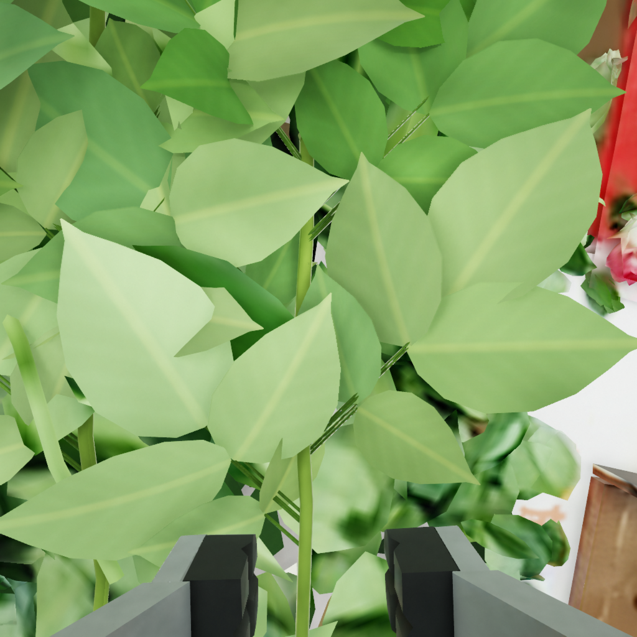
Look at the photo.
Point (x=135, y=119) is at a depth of 4 in.
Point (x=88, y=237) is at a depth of 4 in.
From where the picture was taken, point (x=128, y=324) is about 4 in away.
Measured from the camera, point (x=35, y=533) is 3 in away.
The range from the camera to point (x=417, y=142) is 4 in.
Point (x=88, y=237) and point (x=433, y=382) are 3 in apart.
